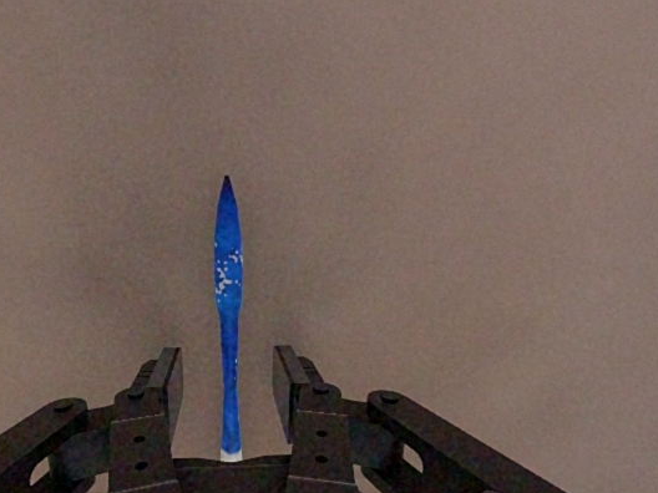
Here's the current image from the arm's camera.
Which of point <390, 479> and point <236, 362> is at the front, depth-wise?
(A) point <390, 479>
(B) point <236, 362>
A
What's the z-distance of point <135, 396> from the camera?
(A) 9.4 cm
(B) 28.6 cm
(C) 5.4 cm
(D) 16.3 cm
A
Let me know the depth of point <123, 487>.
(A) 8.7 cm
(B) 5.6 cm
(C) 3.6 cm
B
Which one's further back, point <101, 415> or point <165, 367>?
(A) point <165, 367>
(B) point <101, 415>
A
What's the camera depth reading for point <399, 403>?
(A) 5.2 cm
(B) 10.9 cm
B
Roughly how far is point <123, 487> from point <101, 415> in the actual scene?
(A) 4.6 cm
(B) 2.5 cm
A
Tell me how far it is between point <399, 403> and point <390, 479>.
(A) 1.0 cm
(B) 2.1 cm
B
